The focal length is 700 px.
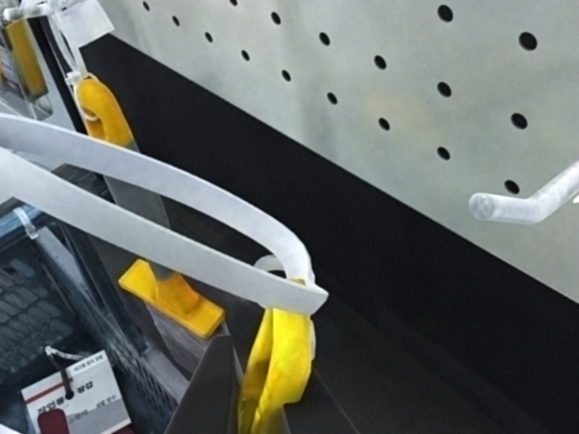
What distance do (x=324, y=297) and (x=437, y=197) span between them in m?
0.209

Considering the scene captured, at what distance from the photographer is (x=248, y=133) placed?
0.537 m

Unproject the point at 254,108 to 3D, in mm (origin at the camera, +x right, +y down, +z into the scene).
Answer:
(-18, -55, 356)

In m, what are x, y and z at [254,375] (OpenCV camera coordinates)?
(-0.005, 0.024, 0.103)

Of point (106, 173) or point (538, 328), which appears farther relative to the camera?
point (538, 328)

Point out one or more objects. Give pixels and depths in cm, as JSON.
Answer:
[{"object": "blue basket", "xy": [99, 313], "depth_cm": 45.7}]

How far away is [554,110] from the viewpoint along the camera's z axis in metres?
0.214

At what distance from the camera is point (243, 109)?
1.202 ft

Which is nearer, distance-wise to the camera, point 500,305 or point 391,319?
point 500,305

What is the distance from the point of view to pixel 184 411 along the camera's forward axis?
0.083 m

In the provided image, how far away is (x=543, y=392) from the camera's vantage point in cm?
42.3

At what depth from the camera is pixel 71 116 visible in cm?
68.8

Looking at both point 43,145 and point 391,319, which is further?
point 391,319

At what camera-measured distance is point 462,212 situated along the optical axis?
0.910 feet

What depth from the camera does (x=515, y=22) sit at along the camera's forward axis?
0.674 feet

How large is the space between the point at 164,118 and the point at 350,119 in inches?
15.16

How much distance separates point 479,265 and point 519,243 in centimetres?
14.0

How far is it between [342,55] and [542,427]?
0.962ft
